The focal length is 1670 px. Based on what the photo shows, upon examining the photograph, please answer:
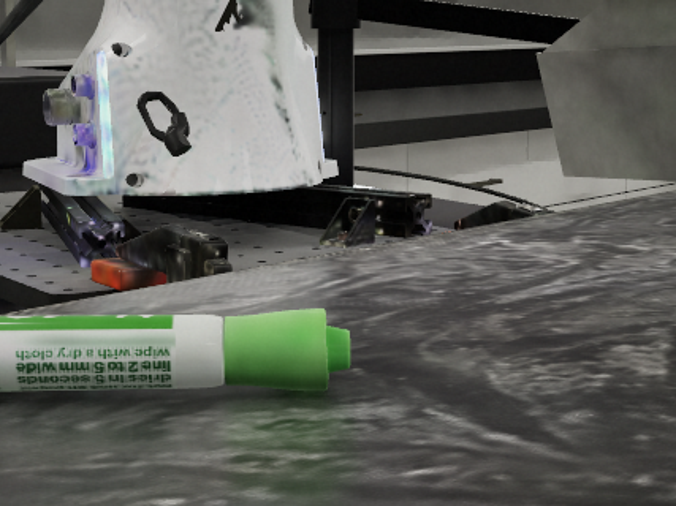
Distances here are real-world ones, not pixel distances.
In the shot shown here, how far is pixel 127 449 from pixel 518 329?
15.3cm

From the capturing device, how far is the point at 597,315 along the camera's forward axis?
47.0 cm

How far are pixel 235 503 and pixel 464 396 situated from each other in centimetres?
9.4

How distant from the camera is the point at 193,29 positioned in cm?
96.5

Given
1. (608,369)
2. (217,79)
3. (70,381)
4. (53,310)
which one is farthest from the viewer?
(217,79)

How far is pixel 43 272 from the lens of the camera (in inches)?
35.34

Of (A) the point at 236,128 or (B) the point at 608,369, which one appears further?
(A) the point at 236,128

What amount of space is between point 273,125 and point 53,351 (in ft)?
2.058

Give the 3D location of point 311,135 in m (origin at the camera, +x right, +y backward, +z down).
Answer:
(-0.017, -1.026, -0.073)

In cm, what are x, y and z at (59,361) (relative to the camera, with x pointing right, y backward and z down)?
(-6.1, -36.7, 2.4)

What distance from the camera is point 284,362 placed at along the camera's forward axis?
36.9 cm

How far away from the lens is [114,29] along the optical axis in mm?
988

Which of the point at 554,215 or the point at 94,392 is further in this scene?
the point at 554,215

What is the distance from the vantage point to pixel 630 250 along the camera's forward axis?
59.7 centimetres

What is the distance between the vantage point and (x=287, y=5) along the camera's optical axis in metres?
1.001

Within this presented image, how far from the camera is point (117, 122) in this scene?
0.976 meters

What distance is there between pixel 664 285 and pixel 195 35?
50.0cm

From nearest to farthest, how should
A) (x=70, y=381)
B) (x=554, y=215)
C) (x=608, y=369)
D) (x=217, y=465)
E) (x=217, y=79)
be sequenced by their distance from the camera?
(x=217, y=465), (x=70, y=381), (x=608, y=369), (x=554, y=215), (x=217, y=79)

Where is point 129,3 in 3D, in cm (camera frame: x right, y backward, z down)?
(-12.3, -98.1, -14.7)

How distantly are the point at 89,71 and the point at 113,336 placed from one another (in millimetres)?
660

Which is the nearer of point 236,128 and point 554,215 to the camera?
point 554,215

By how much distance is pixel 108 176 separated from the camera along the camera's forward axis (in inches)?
38.55

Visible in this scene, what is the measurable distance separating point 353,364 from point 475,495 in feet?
0.371
